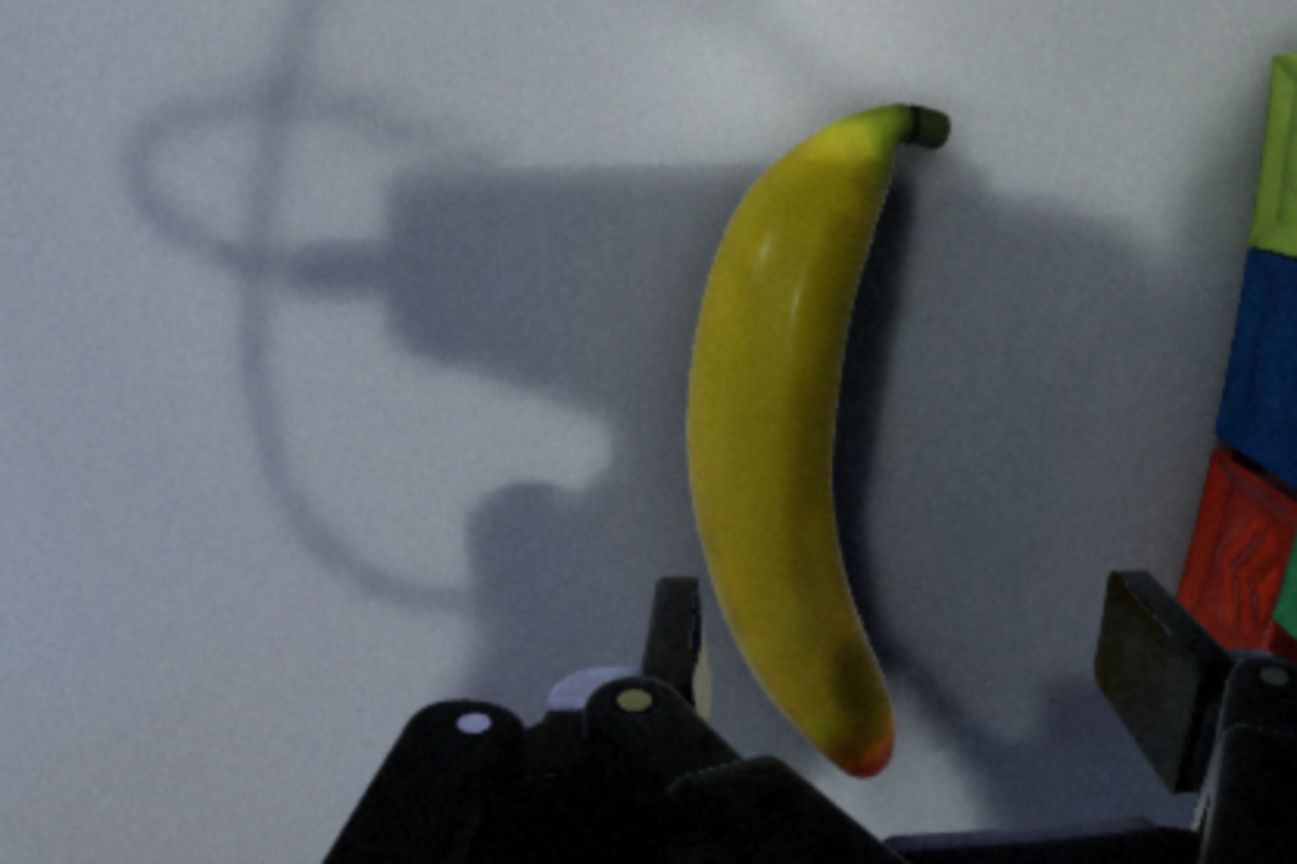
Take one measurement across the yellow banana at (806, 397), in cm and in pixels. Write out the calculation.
Real size ≈ 14.4 cm
Edge pixels: (778, 707), (831, 125)
Apparent size = sqrt((831 - 778)^2 + (707 - 125)^2) = 584 px
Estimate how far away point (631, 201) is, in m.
0.25
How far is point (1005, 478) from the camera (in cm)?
26.5
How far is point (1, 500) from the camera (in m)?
0.28
